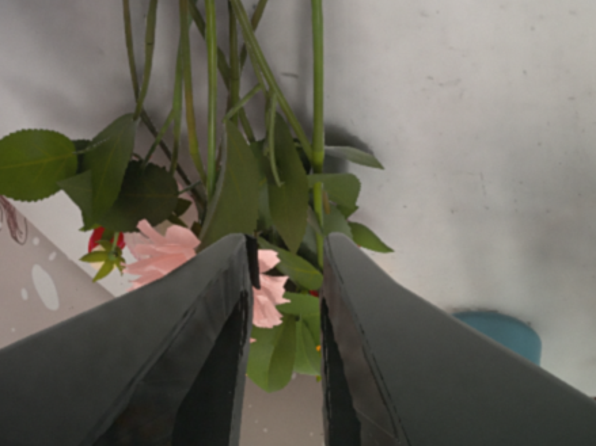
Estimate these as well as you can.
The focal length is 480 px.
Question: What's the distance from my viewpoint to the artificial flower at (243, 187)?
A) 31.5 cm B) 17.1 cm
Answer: B

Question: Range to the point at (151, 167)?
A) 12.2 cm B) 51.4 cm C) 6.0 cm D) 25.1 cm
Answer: D

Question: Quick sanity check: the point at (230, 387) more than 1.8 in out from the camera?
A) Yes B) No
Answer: A

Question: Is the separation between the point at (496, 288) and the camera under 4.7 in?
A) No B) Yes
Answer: A

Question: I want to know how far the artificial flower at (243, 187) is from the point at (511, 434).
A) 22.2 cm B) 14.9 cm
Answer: B

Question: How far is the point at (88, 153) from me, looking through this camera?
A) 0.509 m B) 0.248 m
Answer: B

